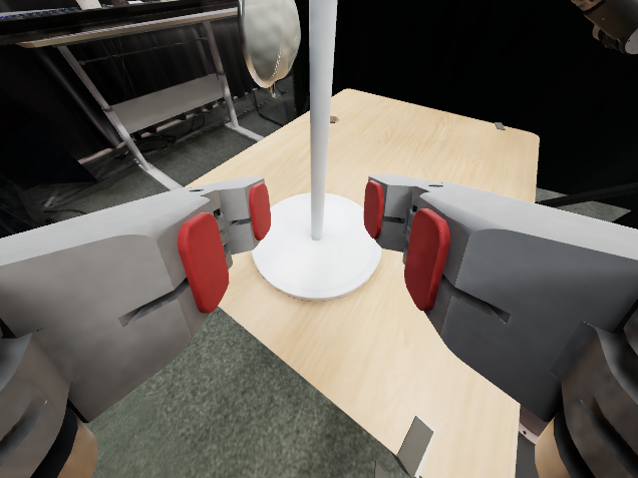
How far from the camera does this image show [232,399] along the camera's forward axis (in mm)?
703

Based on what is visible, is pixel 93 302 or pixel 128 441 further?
pixel 128 441

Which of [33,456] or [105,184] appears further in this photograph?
[105,184]

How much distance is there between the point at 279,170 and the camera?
1.496 ft

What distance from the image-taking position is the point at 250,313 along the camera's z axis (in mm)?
273

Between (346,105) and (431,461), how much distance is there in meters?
0.791

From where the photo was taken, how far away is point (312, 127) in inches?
7.65

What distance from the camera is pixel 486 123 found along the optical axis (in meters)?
0.590

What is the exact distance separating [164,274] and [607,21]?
0.742m

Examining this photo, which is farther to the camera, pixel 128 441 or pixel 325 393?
pixel 128 441

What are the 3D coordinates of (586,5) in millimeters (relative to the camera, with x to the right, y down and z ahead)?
(467, -408, 356)

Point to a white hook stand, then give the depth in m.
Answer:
(334,252), 0.316 m

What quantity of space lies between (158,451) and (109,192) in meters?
1.437

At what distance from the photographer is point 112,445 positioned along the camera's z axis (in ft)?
2.091

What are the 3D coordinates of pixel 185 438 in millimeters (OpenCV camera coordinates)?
(-412, 617, 646)

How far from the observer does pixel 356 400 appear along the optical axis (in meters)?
0.219

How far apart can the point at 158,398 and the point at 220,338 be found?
0.795 ft

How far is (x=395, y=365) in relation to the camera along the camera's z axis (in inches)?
9.35
